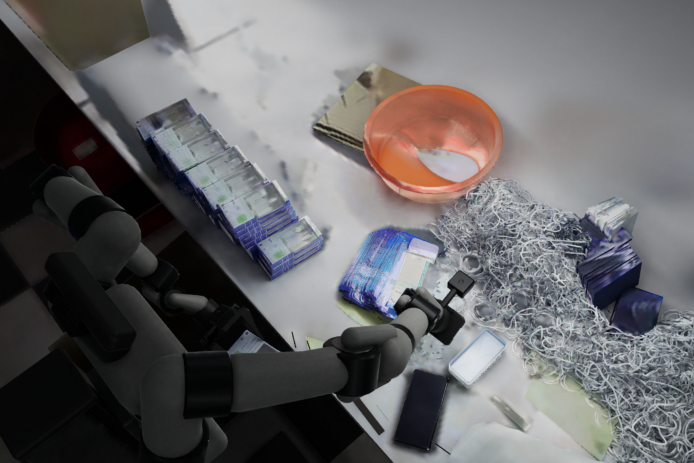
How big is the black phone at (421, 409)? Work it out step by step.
True size ≈ 16.3 cm
Edges: (411, 446), (432, 373)
Size in pixels = √((432 − 411)² + (446 − 373)²) = 76 px
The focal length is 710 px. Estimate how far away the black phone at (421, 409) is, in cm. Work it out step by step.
Depth = focal length × true size / size in pixels = 710 × 16.3 / 76 = 152.3 cm
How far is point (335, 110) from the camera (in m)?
1.979
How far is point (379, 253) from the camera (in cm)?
171.8
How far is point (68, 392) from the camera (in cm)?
101.6
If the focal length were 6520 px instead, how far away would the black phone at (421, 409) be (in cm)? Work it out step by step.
Depth = focal length × true size / size in pixels = 6520 × 16.3 / 76 = 1398.4 cm
